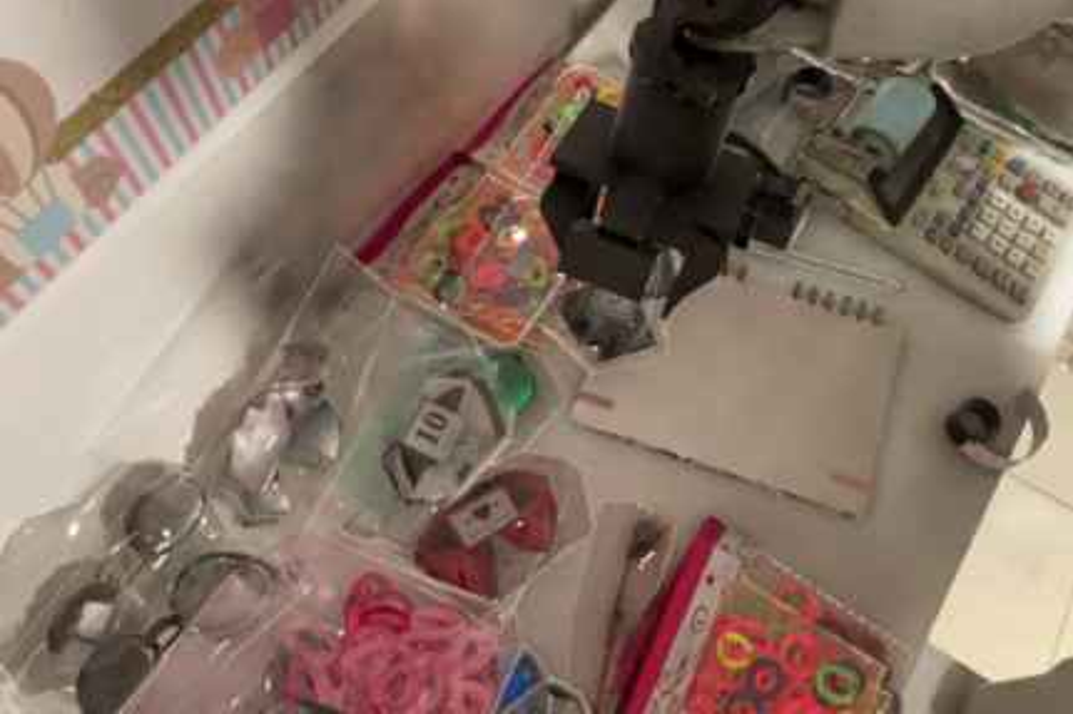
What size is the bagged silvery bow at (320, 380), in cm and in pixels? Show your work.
True span ≈ 15.7 cm
Endpoints: (239, 505), (384, 283)
Apparent span = √((384 - 239)² + (505 - 283)²) = 265 px
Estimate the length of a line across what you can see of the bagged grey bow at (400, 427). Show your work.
True span ≈ 11.9 cm
Endpoints: (343, 489), (477, 345)
Apparent span = √((477 - 343)² + (489 - 345)²) = 197 px
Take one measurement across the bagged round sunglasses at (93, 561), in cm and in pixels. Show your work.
True span ≈ 7.6 cm
Endpoints: (61, 508), (134, 626)
Apparent span = √((134 - 61)² + (626 - 508)²) = 139 px
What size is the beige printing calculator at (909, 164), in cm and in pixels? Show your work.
True span ≈ 21.2 cm
Endpoints: (826, 109), (1057, 263)
Apparent span = √((1057 - 826)² + (263 - 109)²) = 278 px
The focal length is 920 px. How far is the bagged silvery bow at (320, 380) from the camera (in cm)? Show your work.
Depth = focal length · true span / apparent span = 920 · 15.7 / 265 = 54.5 cm
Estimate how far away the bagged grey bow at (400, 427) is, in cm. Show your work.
Depth = focal length · true span / apparent span = 920 · 11.9 / 197 = 55.6 cm
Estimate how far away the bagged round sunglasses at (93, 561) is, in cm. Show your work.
Depth = focal length · true span / apparent span = 920 · 7.6 / 139 = 50.3 cm
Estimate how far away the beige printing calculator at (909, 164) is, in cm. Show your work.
Depth = focal length · true span / apparent span = 920 · 21.2 / 278 = 70.2 cm
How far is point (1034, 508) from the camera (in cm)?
165.4
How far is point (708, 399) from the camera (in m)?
0.633
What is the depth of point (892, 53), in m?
0.426
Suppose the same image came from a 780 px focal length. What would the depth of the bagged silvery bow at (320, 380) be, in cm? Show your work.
Depth = focal length · true span / apparent span = 780 · 15.7 / 265 = 46.2 cm
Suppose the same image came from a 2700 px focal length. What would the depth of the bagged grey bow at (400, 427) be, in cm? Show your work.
Depth = focal length · true span / apparent span = 2700 · 11.9 / 197 = 163.1 cm
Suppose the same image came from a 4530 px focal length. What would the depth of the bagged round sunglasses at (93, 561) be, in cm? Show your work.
Depth = focal length · true span / apparent span = 4530 · 7.6 / 139 = 247.7 cm
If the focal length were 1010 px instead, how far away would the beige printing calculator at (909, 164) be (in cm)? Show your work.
Depth = focal length · true span / apparent span = 1010 · 21.2 / 278 = 77.0 cm
